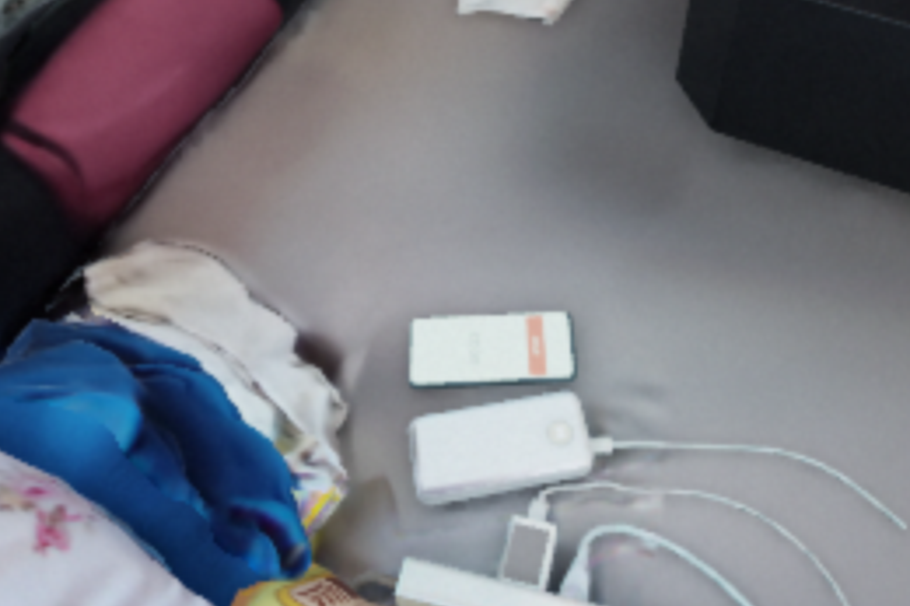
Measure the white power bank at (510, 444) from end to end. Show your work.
Real size ≈ 15.1 cm
Opposite edges: (413, 463), (587, 431)
Size in the image = √((587 − 413)² + (463 − 431)²) = 177 px
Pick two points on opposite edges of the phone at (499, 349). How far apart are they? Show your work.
Real size ≈ 15.3 cm
Opposite edges: (409, 354), (573, 346)
Size in the image = √((573 − 409)² + (354 − 346)²) = 164 px
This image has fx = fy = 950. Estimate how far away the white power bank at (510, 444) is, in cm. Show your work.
Distance = focal length × real size ÷ size in the image = 950 × 15.1 ÷ 177 = 81.0 cm
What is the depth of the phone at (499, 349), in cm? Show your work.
Distance = focal length × real size ÷ size in the image = 950 × 15.3 ÷ 164 = 88.6 cm
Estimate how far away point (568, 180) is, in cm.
104.5
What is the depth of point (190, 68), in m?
1.040
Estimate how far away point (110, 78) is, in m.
0.983
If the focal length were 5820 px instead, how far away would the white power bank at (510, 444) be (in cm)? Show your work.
Distance = focal length × real size ÷ size in the image = 5820 × 15.1 ÷ 177 = 496.5 cm
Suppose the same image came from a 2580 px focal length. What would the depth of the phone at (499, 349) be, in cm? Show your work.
Distance = focal length × real size ÷ size in the image = 2580 × 15.3 ÷ 164 = 240.7 cm
